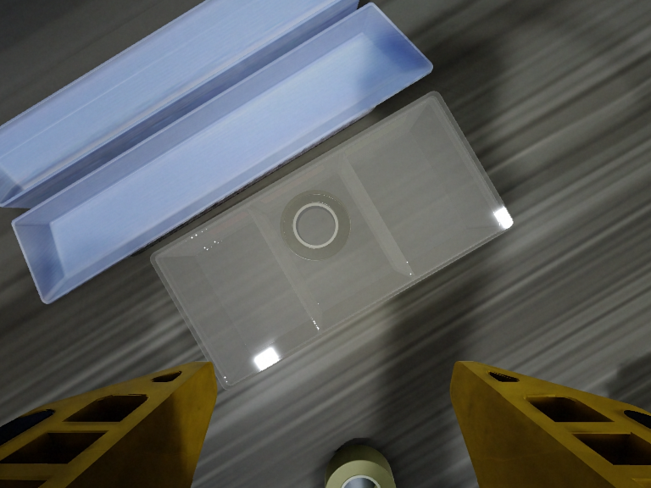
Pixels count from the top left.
What is the fingertip distance to point (55,115), in cm?
22.6cm
left or right of the jaws: point (292,167)
Left
So is point (103,6) left of the fingers, or right of them?
Left
How should the TCP move vertically in its camera image, up or down, to point straight at point (103,6)?
Up
What vertical correction in the tool frame aligns the tool tip with point (292,167), in cm?
Up 4.1cm
How far ahead of your fingertips is point (103,6), counting only the way the gripper faces, in cm?
22.7cm
